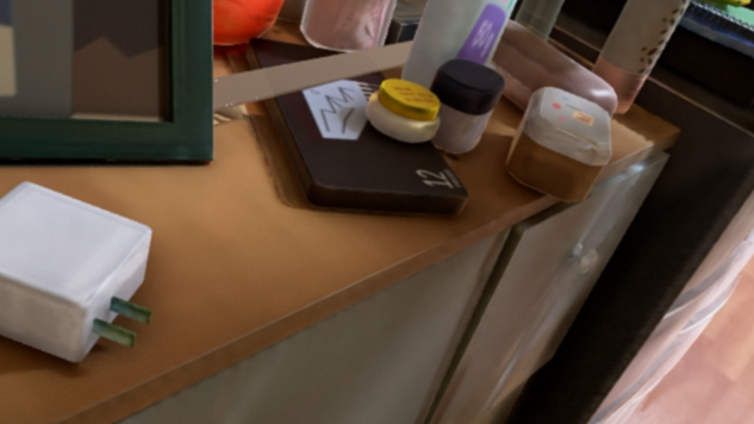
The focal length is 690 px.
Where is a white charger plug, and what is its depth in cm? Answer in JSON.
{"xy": [12, 290], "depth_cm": 23.2}
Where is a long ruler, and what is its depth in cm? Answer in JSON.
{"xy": [315, 75], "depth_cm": 47.6}
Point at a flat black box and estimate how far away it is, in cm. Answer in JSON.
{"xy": [403, 172], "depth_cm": 40.4}
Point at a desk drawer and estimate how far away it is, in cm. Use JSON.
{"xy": [517, 287], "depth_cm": 52.2}
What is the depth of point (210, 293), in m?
0.29
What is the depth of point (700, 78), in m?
0.65
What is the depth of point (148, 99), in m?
0.36
